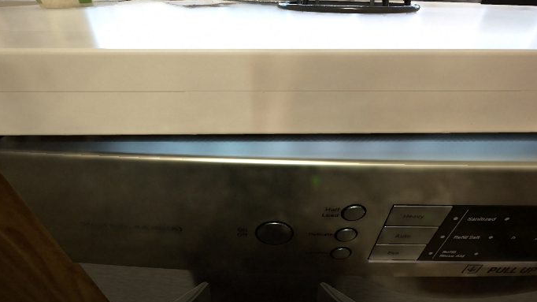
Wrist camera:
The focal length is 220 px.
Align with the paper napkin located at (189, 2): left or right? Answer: left
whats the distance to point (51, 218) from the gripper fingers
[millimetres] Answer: 131 mm
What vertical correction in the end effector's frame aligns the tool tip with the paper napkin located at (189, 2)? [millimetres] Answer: 172 mm up
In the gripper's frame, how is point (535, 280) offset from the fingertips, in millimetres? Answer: 205 mm right, 61 mm down and 49 mm forward
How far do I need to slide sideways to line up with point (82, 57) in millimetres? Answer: 69 mm left
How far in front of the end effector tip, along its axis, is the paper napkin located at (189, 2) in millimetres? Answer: 358 mm
